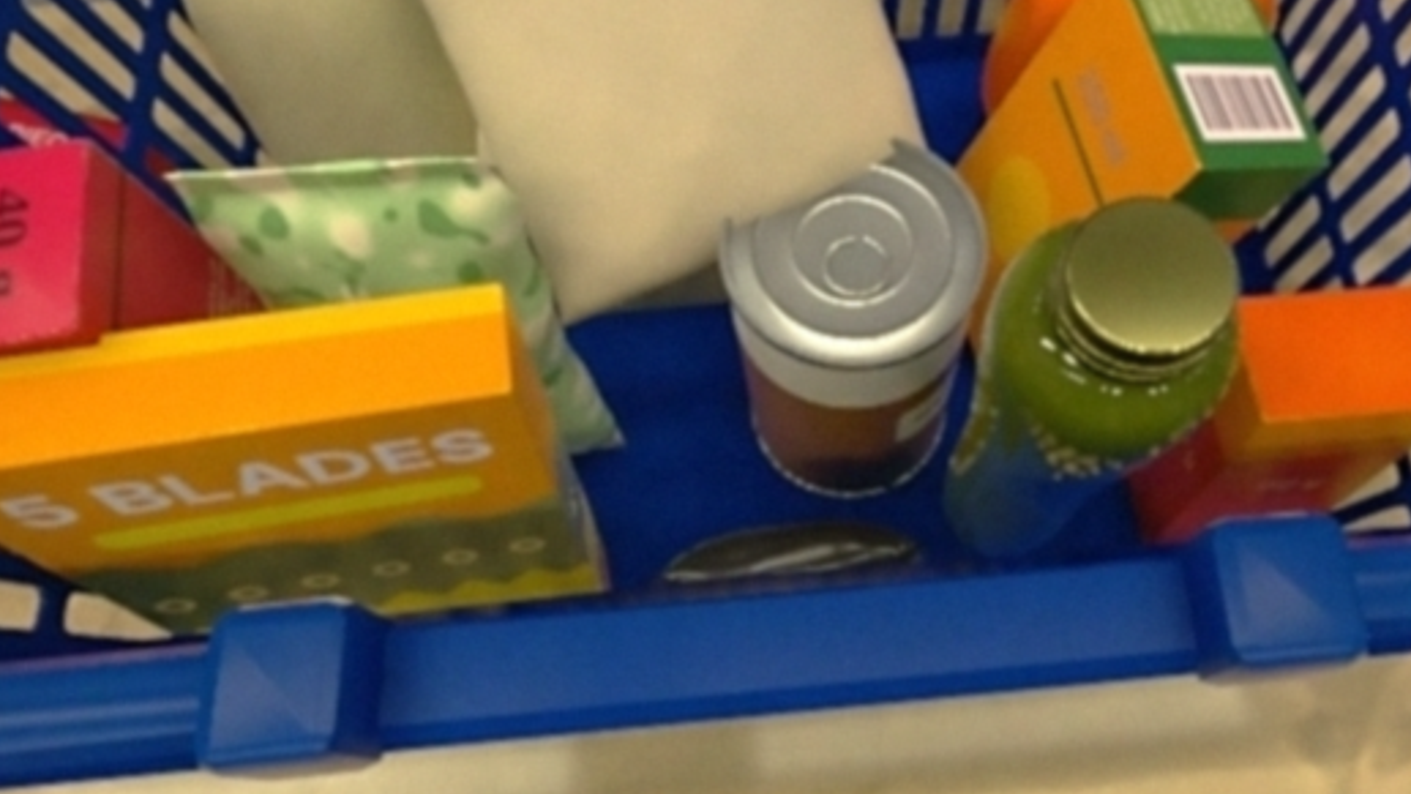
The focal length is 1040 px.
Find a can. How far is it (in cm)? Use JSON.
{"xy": [825, 323], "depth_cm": 25.3}
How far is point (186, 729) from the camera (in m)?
0.121
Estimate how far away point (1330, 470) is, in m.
0.283
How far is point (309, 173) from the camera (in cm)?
21.1
